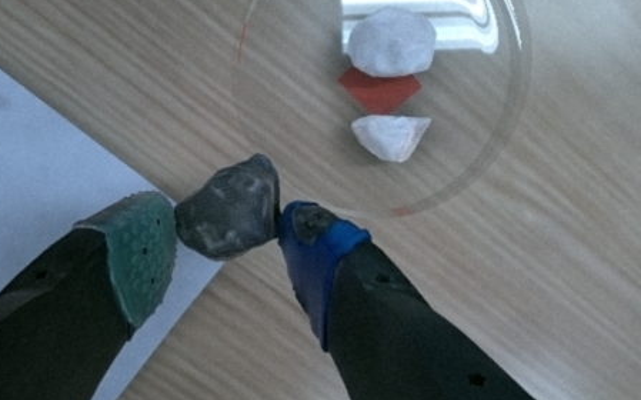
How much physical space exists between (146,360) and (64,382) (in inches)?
3.83

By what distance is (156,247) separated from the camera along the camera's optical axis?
0.320 ft

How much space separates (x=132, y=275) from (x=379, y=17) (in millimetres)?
103

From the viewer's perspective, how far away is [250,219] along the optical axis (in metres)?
0.105

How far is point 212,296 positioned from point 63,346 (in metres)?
0.095

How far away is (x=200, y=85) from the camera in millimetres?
156

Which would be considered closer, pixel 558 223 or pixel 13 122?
pixel 13 122

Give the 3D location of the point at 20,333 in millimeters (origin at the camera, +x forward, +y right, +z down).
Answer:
(63, -44, 20)

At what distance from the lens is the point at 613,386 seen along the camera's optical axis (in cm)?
20.3

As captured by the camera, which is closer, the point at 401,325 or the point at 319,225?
the point at 401,325

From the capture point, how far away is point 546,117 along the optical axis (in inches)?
6.99

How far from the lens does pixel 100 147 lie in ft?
0.497

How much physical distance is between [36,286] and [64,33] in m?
0.108

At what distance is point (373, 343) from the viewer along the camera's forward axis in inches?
3.07

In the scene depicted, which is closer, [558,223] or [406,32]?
[406,32]

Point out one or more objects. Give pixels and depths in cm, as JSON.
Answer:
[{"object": "dark grey mineral", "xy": [234, 225], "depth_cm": 10.7}, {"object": "white mineral", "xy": [389, 47], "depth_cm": 14.2}]

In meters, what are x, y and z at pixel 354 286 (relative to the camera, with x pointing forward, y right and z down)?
(0.083, 0.006, 0.016)

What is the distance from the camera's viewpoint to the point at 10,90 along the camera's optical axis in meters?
0.144
